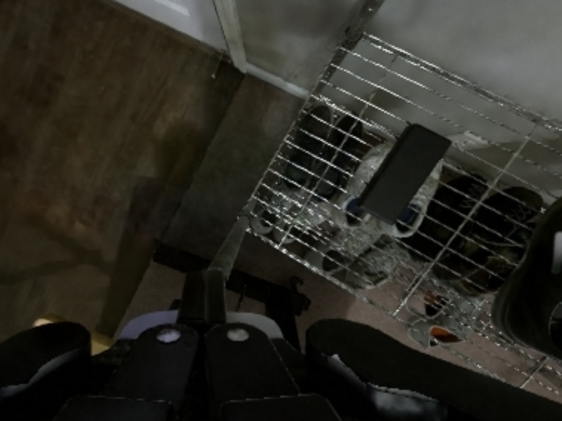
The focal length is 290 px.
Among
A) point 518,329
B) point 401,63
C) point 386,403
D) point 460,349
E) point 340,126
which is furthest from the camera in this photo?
point 460,349

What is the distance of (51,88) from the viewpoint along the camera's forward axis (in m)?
1.021

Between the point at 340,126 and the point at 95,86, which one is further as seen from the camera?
the point at 95,86

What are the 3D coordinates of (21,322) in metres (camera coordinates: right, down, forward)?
(-1.273, 0.554, 1.154)

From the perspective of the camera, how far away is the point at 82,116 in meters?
1.049

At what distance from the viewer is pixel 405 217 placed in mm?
996

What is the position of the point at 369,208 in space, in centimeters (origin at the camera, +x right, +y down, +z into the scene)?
(13.2, -0.6, 54.1)

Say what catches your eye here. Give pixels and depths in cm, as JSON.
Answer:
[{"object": "black rectangular block", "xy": [398, 180], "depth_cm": 53.7}]

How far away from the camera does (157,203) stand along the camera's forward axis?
1.124 meters

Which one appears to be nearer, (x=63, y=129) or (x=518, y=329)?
(x=518, y=329)

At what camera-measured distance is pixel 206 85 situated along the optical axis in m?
1.075

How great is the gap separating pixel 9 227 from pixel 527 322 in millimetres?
1719

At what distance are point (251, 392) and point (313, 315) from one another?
4.083ft

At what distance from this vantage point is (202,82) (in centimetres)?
107.2

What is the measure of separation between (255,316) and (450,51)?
61.7 centimetres

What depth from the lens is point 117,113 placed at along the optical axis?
1060mm

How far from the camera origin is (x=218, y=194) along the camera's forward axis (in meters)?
1.130

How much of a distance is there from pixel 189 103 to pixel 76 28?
0.586 meters
